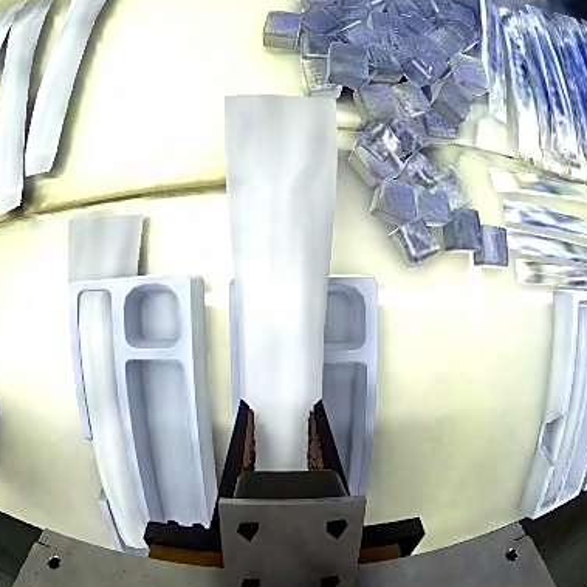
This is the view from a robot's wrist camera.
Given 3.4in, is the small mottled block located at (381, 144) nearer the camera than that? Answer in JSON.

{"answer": false}

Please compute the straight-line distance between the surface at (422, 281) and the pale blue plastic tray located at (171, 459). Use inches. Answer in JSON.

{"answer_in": 9.1}

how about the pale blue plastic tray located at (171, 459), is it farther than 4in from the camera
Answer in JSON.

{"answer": true}

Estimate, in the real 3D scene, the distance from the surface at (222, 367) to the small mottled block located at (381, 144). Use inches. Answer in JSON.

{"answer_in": 7.7}

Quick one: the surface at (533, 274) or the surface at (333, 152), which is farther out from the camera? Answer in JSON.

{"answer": "surface at (533, 274)"}

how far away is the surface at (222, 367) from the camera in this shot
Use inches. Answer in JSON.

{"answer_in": 8.2}

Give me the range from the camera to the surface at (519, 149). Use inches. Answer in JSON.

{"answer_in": 8.3}

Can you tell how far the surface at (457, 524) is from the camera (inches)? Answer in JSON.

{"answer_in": 8.6}

